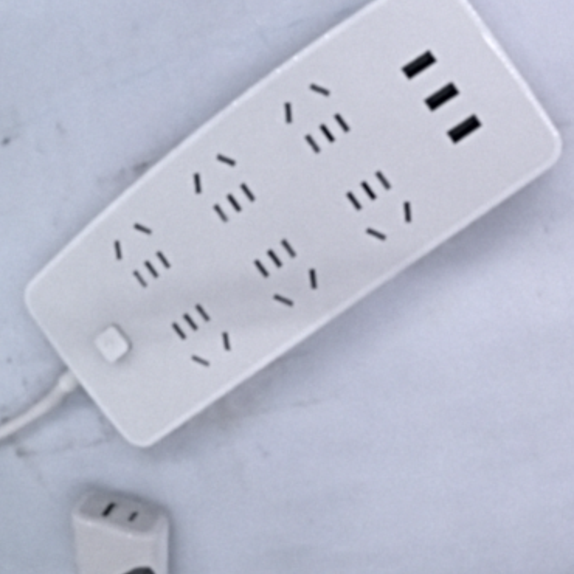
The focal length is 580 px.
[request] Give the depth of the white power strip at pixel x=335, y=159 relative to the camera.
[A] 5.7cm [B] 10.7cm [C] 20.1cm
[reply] [C] 20.1cm
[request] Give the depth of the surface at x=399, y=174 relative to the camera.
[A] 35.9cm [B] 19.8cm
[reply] [B] 19.8cm
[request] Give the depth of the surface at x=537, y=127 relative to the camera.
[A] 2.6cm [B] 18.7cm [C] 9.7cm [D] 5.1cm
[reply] [B] 18.7cm
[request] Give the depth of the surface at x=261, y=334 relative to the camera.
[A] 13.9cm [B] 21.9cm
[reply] [B] 21.9cm
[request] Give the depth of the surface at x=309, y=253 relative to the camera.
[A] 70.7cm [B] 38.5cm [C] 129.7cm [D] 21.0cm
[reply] [D] 21.0cm
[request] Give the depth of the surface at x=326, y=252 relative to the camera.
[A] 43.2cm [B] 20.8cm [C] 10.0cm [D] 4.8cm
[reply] [B] 20.8cm
